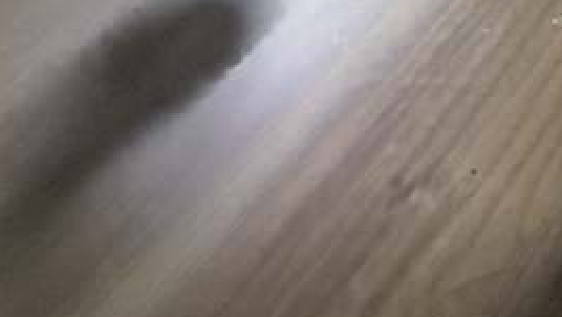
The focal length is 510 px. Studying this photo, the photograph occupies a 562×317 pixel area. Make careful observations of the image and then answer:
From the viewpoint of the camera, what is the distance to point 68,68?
147 mm

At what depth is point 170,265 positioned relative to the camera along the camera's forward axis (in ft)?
0.474

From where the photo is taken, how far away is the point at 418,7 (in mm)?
174

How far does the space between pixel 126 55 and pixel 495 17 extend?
12.7 centimetres

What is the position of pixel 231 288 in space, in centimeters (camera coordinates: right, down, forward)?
(-1.3, 3.8, 14.7)

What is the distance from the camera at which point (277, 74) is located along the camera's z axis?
0.159m

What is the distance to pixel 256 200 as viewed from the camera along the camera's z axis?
0.152m

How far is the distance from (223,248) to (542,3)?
5.88 inches

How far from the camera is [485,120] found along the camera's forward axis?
174 mm

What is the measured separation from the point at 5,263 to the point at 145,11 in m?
0.076

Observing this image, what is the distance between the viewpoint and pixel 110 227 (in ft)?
0.468

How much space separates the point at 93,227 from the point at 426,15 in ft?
0.411

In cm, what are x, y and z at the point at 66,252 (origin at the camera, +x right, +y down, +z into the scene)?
(-5.5, 2.5, 14.0)

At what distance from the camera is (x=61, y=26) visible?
148mm

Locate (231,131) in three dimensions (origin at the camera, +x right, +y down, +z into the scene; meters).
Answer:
(-0.013, -0.008, 0.154)

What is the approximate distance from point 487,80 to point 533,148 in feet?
0.100

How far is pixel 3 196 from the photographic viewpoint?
139mm
